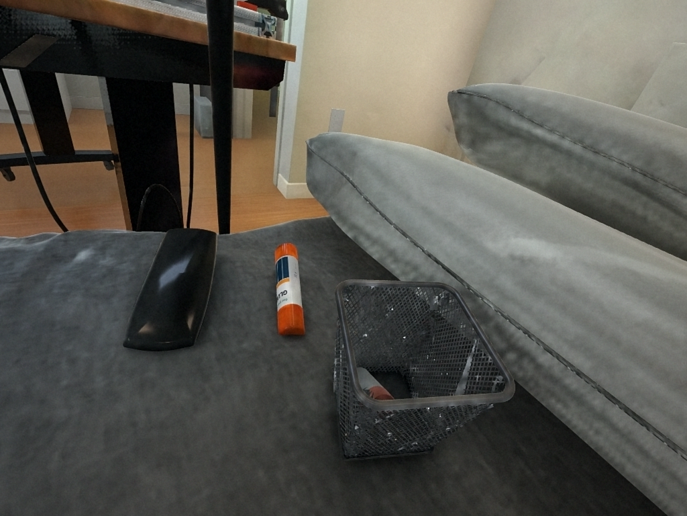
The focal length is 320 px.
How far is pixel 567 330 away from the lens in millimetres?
208

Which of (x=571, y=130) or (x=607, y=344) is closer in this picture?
(x=607, y=344)

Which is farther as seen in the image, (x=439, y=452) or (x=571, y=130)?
(x=571, y=130)

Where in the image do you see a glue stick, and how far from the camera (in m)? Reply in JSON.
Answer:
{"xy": [283, 258], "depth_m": 0.354}

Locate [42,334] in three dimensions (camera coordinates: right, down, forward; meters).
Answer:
(-0.252, 0.064, 0.265)

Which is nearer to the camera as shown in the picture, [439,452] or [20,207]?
[439,452]

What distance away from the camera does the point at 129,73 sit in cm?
50.1

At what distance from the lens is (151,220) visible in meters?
0.649

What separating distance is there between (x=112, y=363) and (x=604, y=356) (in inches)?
13.94

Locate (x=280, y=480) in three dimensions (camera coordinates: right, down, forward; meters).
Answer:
(-0.044, 0.154, 0.218)

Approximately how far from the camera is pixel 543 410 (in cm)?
29.4

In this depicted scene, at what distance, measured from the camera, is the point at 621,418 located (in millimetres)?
183

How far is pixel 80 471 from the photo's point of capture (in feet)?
0.649

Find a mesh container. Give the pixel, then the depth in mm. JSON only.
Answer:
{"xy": [357, 442], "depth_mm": 204}

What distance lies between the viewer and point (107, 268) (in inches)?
13.22

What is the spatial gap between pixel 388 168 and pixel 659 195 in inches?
12.06

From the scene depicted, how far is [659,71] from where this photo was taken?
1.133 meters

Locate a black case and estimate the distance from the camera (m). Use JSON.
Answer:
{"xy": [179, 323], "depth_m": 0.283}

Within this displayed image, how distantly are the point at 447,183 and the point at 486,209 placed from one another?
2.15 inches

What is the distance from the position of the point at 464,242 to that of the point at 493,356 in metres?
0.108
